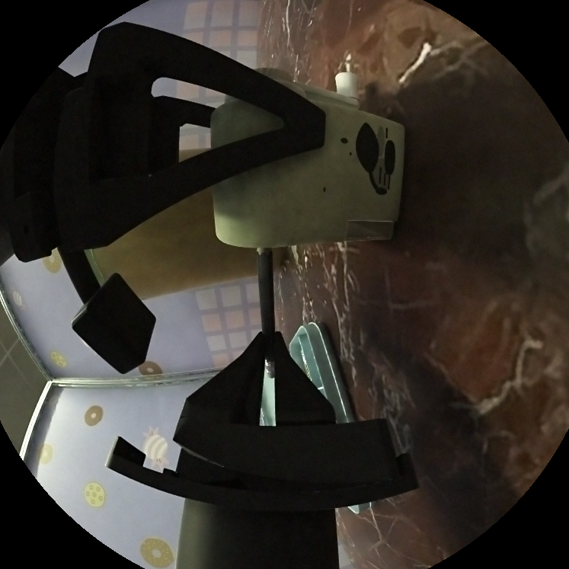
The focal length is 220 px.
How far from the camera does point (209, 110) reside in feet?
0.278

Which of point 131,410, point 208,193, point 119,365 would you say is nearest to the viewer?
point 119,365

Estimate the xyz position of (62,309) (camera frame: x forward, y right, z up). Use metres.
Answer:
(0.421, -0.686, -0.076)

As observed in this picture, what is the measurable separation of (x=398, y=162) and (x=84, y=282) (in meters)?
0.160

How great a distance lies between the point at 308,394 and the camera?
70 millimetres

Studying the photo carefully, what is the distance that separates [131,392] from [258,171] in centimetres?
82.2

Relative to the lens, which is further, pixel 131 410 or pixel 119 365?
pixel 131 410

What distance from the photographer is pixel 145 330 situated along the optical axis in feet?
0.339

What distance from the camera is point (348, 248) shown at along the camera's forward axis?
144mm

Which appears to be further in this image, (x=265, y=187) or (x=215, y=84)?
(x=265, y=187)

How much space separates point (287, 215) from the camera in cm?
7.7

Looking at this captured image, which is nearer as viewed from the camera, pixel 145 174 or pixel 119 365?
pixel 145 174

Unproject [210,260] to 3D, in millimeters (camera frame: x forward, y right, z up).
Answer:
(261, -92, 30)

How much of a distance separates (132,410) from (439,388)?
0.784 m

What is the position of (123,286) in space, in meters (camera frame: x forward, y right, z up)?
(0.102, -0.092, -0.001)

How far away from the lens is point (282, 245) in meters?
0.083

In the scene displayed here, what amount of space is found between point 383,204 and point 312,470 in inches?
4.08

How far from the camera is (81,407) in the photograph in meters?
0.439

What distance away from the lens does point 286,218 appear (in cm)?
7.7

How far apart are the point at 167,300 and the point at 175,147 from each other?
20.50 inches

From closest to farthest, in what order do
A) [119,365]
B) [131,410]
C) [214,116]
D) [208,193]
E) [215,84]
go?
[215,84]
[214,116]
[119,365]
[208,193]
[131,410]

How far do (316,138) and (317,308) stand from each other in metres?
0.170

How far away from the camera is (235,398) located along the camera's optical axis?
67mm
